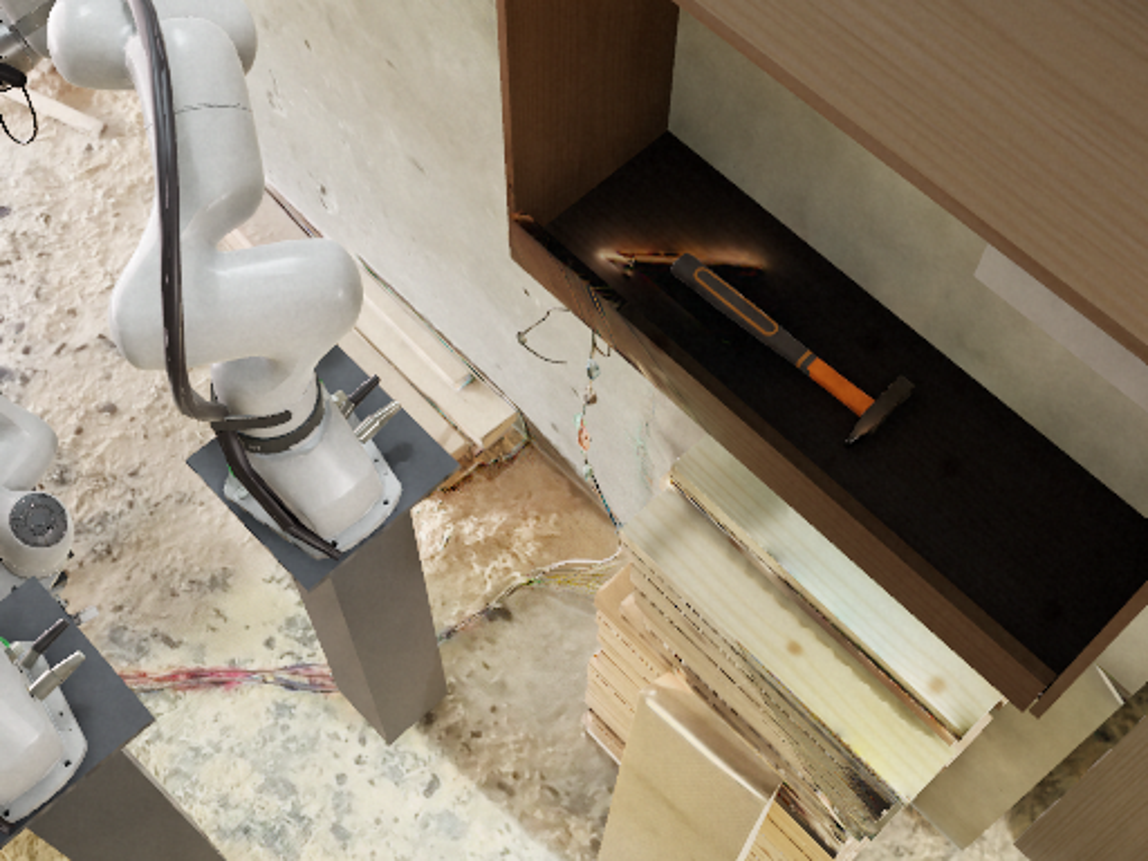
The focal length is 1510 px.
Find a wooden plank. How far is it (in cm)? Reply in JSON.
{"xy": [859, 723], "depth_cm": 178.7}
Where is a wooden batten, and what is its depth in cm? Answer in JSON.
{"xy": [449, 364], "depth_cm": 278.6}
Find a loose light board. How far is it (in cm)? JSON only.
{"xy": [716, 799], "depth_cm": 205.2}
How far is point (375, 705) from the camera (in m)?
2.40
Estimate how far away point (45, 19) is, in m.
1.91
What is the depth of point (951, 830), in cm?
248.5
